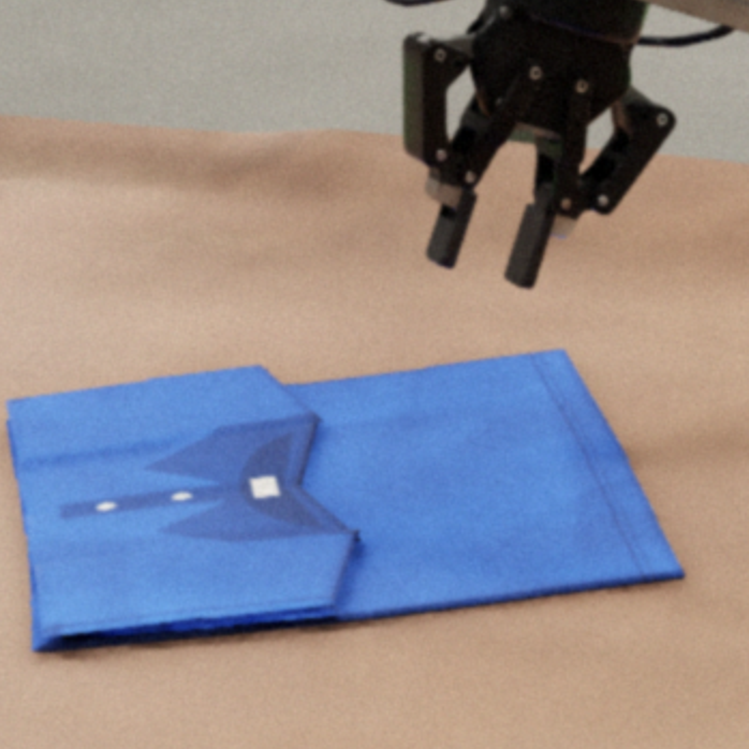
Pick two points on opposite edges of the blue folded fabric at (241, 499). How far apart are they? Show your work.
Actual size ≈ 28.9 cm
Edge pixels: (23, 523), (628, 459)
Size in pixels = √((628 - 23)² + (523 - 459)²) = 608 px
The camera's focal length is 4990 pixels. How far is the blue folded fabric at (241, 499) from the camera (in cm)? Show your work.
Depth = focal length × actual size / size in pixels = 4990 × 28.9 / 608 = 237.2 cm
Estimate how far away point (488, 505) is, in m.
2.340
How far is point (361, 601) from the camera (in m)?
2.247
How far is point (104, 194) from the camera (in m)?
2.809
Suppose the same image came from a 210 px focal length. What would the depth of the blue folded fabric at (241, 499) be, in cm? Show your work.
Depth = focal length × actual size / size in pixels = 210 × 28.9 / 608 = 10.0 cm
